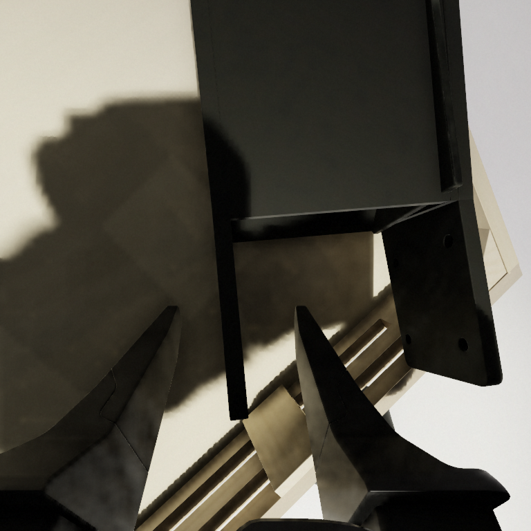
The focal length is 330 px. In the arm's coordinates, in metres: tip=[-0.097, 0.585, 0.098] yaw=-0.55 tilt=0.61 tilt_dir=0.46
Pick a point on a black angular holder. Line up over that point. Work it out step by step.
Black angular holder: pixel (327, 106)
Where the gripper would land: (224, 297)
Error right in the picture ≈ 0.025 m
Error up in the picture ≈ 0.075 m
Picture right, in the arm's axes = (cos(yaw), sin(yaw)) = (cos(-0.55), sin(-0.55)) = (0.853, -0.523)
Picture up, in the arm's axes = (-sin(yaw), cos(yaw)) = (0.523, 0.853)
Move = error right × picture right + error up × picture up = 0.025 × (0.853, -0.523) + 0.075 × (0.523, 0.853) = (0.061, 0.051) m
New position = tip + move = (-0.097, 0.585) + (0.061, 0.051) = (-0.036, 0.636) m
Length of the move = √(0.061² + 0.051²) = 0.080 m
Lined up already (within 0.02 m)? 0.080 ≥ 0.02, so no
